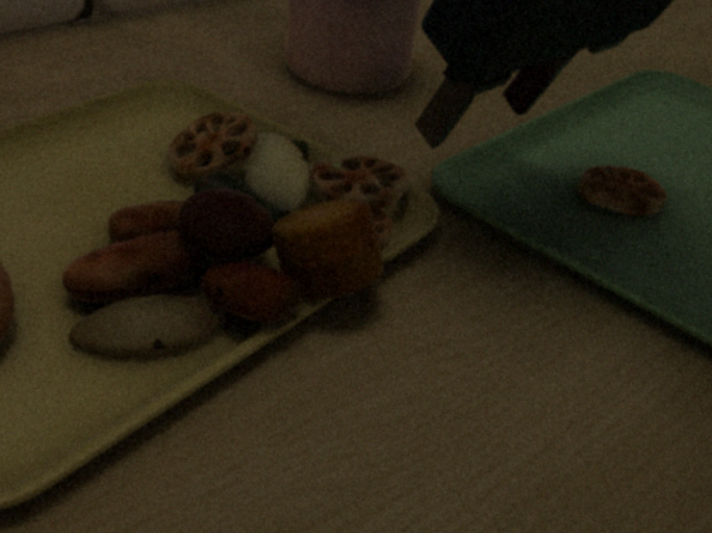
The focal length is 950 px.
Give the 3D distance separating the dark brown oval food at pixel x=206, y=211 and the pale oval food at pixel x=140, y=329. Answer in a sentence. The direct distance between the dark brown oval food at pixel x=206, y=211 and the pale oval food at pixel x=140, y=329 works out to 2.6 inches.
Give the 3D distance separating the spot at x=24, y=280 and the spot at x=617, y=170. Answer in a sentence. The direct distance between the spot at x=24, y=280 and the spot at x=617, y=170 works out to 13.9 inches.
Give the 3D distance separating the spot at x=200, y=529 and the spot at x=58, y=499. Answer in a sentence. The direct distance between the spot at x=200, y=529 and the spot at x=58, y=499 works out to 2.1 inches.
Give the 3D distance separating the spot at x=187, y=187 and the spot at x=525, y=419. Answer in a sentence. The direct distance between the spot at x=187, y=187 and the spot at x=525, y=419 works out to 9.0 inches.
